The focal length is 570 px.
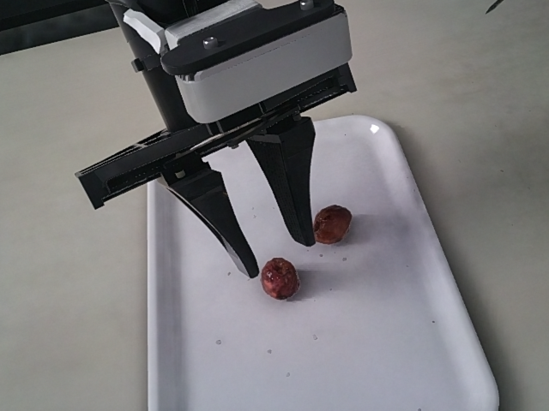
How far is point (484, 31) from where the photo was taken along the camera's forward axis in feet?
1.735

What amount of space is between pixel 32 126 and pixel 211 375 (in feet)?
0.977

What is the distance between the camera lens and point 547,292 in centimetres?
35.8

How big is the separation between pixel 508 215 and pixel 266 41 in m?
0.250

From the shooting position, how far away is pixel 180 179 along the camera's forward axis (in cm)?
29.9

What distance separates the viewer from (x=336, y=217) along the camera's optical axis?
37.4 centimetres

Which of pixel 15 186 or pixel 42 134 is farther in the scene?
pixel 42 134

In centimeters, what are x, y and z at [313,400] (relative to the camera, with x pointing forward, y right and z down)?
(32.5, 2.2, 11.2)

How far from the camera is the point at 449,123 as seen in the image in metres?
0.459

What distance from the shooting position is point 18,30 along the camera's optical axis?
0.599 meters

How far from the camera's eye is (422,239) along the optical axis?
38.0 cm

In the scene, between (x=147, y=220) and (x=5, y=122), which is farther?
(x=5, y=122)

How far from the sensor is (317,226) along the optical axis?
0.384 metres

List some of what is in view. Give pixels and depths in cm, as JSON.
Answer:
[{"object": "red date", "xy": [286, 278], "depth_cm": 35.3}]

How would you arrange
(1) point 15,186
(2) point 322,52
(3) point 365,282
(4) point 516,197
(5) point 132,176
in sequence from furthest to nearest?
1. (1) point 15,186
2. (4) point 516,197
3. (3) point 365,282
4. (5) point 132,176
5. (2) point 322,52

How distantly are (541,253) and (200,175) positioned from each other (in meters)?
0.236

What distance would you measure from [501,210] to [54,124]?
37.8cm

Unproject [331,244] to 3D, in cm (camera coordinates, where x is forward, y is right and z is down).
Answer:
(39.1, 3.9, 2.7)
